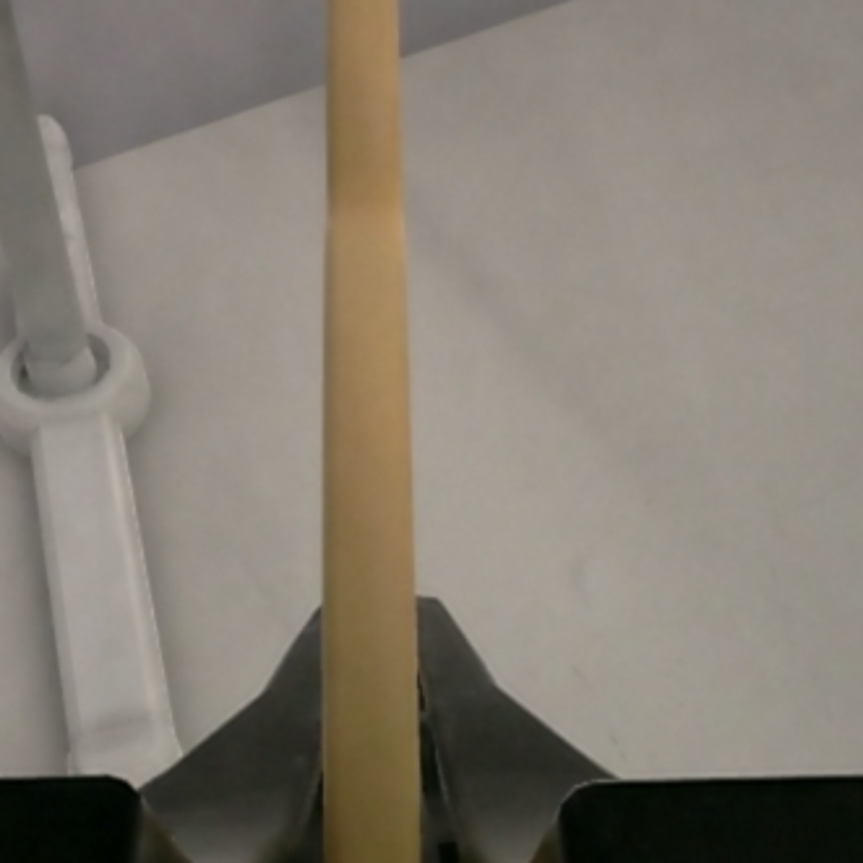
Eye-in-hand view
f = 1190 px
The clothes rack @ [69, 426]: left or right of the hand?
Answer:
Left.
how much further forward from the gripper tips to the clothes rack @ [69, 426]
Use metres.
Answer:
0.231 metres.
